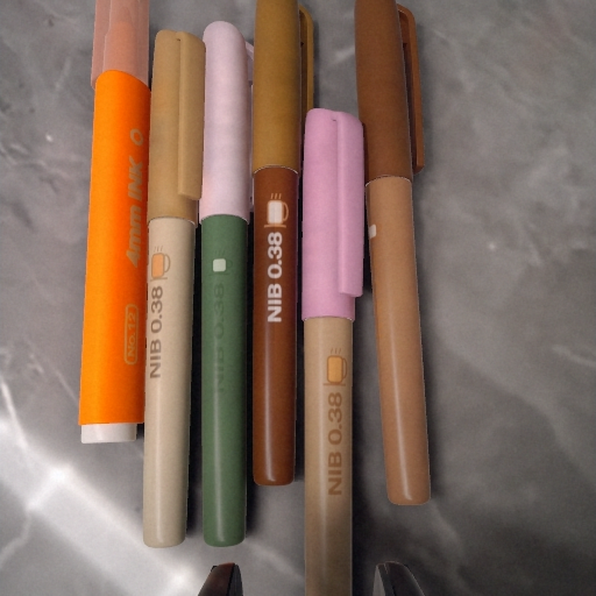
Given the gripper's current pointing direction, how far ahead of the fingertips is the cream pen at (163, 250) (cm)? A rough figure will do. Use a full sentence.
The cream pen at (163, 250) lies ahead of the gripper tips, along the gripper axis, by 7 centimeters.

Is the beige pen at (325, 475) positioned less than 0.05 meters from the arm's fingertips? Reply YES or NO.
YES.

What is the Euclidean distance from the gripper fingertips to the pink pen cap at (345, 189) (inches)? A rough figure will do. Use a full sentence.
Distance from the claw tips to the pink pen cap at (345, 189) is estimated at 3 inches.

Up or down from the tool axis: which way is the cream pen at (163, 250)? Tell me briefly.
Move up.

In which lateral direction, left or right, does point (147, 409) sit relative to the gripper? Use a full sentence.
Horizontally, point (147, 409) is offset from the gripper to the left.

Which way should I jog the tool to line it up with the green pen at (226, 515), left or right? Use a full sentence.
From the hand's current position, the green pen at (226, 515) is to the left.

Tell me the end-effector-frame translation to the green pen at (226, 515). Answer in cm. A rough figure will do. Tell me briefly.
You'd move 2 centimeters left, 1 centimeter down and 3 centimeters forward.

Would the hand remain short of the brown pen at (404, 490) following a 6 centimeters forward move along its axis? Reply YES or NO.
NO.

